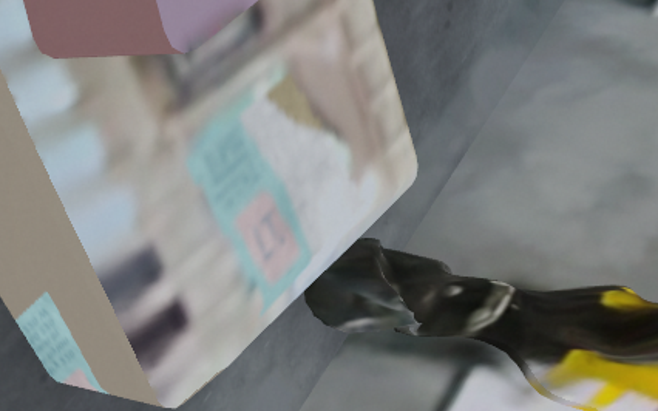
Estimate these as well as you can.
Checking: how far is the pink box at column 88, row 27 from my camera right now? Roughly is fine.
37 cm.
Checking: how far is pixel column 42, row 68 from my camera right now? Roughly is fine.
39 cm.
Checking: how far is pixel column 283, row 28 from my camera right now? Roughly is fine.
49 cm.
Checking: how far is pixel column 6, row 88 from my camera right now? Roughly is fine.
39 cm.
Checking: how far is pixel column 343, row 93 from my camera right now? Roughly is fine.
53 cm.
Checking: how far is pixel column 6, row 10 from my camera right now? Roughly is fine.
38 cm.
